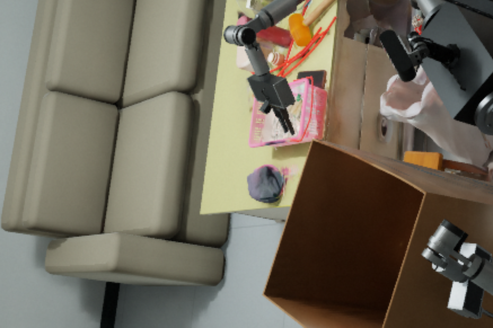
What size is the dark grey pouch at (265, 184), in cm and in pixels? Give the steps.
Physical span ~ 13.5 cm
Opposite edges: (265, 164), (265, 202)
Span in the image = 202 - 164 = 38 px
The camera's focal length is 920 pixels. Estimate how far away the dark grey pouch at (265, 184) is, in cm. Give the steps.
Distance = focal length * physical span / span in the image = 920 * 13.5 / 38 = 326.8 cm
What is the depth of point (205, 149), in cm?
439.7
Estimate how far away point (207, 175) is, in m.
3.726
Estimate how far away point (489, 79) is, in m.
2.223
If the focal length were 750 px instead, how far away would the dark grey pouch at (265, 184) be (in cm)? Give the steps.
Distance = focal length * physical span / span in the image = 750 * 13.5 / 38 = 266.4 cm
